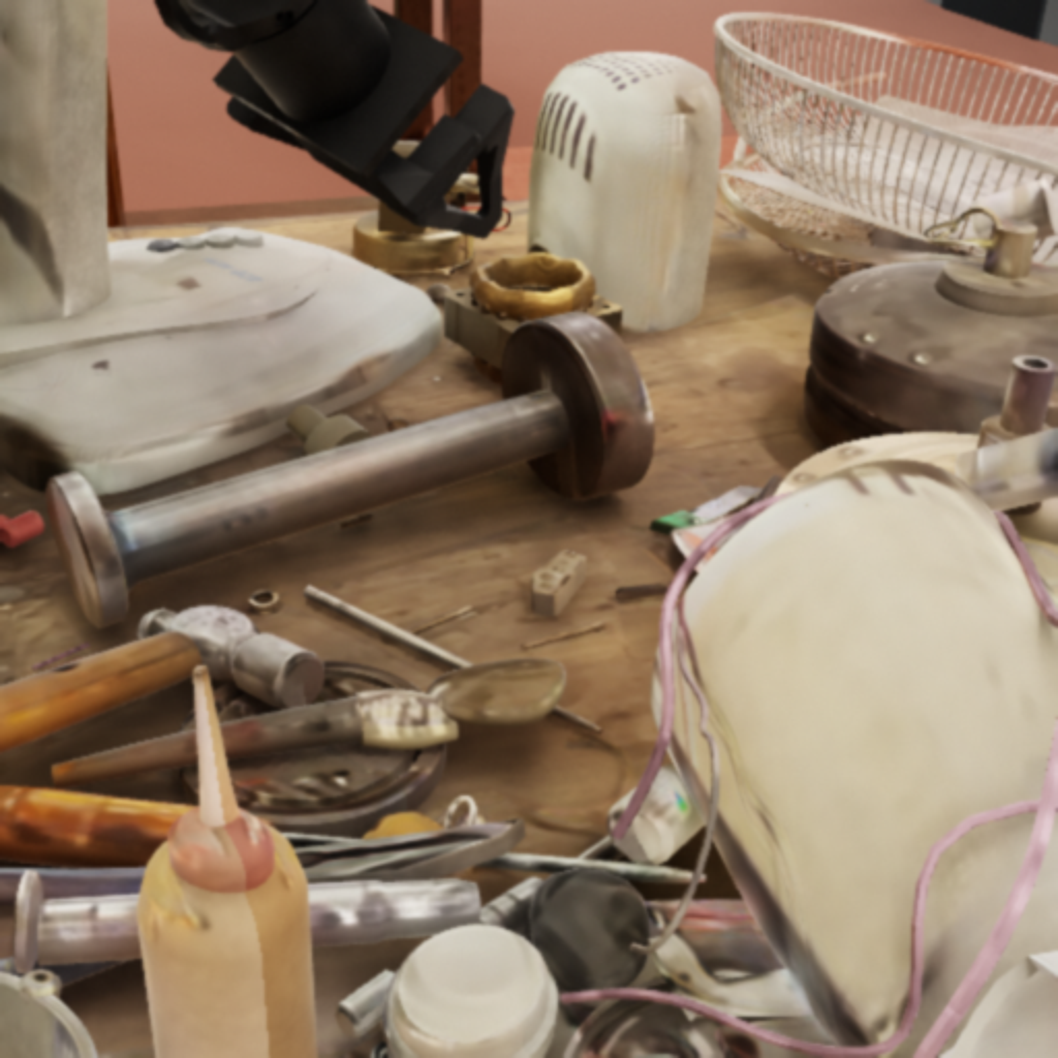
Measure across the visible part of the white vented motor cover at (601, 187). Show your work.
Physical span ≈ 10.7 cm
Edges: (529, 179), (714, 201)
Apparent span = √((714 - 529)² + (201 - 179)²) = 186 px
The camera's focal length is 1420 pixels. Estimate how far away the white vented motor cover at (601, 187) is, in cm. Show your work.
Distance = focal length · physical span / apparent span = 1420 · 10.7 / 186 = 81.7 cm
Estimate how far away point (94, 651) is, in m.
0.537
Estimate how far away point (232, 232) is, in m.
0.848
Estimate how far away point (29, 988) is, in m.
0.342
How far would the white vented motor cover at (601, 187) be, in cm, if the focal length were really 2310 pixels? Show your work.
Distance = focal length · physical span / apparent span = 2310 · 10.7 / 186 = 132.9 cm
